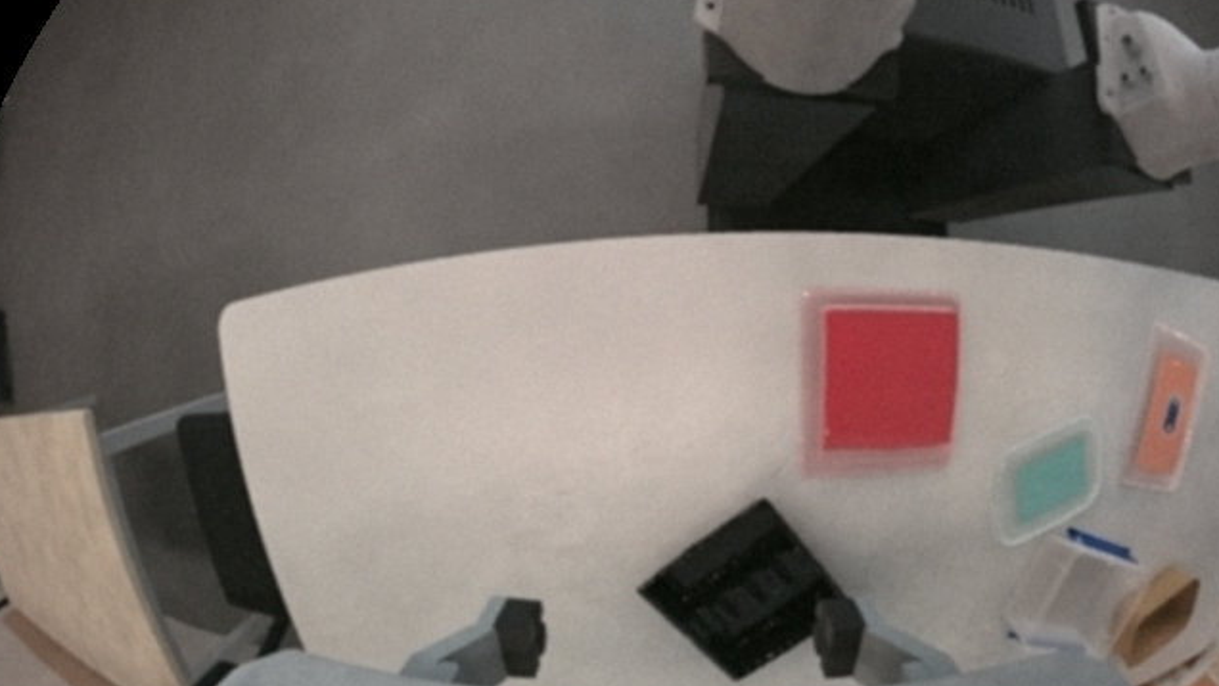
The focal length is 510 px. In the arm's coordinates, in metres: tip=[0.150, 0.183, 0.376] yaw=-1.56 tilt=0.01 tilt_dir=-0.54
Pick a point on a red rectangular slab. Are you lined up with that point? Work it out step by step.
Red rectangular slab: at (863, 416)
Spot straight below the gripper: (677, 397)
Error right in the image ≈ 0.161 m
Error up in the image ≈ -0.010 m
Image right, in the arm's axes = (cos(yaw), sin(yaw)) = (cos(-1.56), sin(-1.56)) = (0.011, -1.000)
Image up, in the arm's axes = (-sin(yaw), cos(yaw)) = (1.000, 0.011)
Move = error right × image right + error up × image up = 0.161 × (0.011, -1.000) + (-0.010) × (1.000, 0.011) = (-0.008, -0.161) m
Goal = tip + move = (0.150, 0.183) + (-0.008, -0.161) = (0.142, 0.022) m
Distance to move = √((-0.008)² + (-0.161)²) = 0.161 m
Lined up (within 0.02 m)? 0.161 ≥ 0.02, so no
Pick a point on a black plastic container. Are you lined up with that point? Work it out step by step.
Black plastic container: at (767, 585)
Spot straight below the gripper: (677, 397)
Error right in the image ≈ 0.086 m
Error up in the image ≈ -0.174 m
Image right, in the arm's axes = (cos(yaw), sin(yaw)) = (cos(-1.56), sin(-1.56)) = (0.011, -1.000)
Image up, in the arm's axes = (-sin(yaw), cos(yaw)) = (1.000, 0.011)
Move = error right × image right + error up × image up = 0.086 × (0.011, -1.000) + (-0.174) × (1.000, 0.011) = (-0.173, -0.088) m
Goal = tip + move = (0.150, 0.183) + (-0.173, -0.088) = (-0.023, 0.095) m
Distance to move = √((-0.173)² + (-0.088)²) = 0.194 m
Lined up (within 0.02 m)? 0.194 ≥ 0.02, so no
